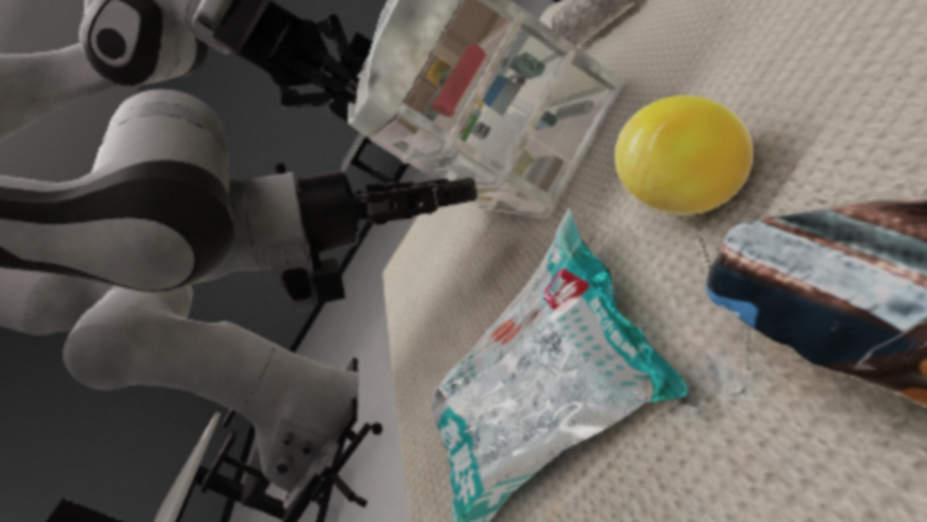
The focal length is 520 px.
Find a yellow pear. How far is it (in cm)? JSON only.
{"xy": [653, 146], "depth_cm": 30.4}
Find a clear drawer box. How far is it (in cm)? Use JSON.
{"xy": [560, 95], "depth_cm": 52.1}
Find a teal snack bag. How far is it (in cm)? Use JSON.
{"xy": [544, 356], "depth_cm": 34.6}
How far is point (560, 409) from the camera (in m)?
0.323
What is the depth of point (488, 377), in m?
0.387
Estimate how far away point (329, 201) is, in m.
0.477
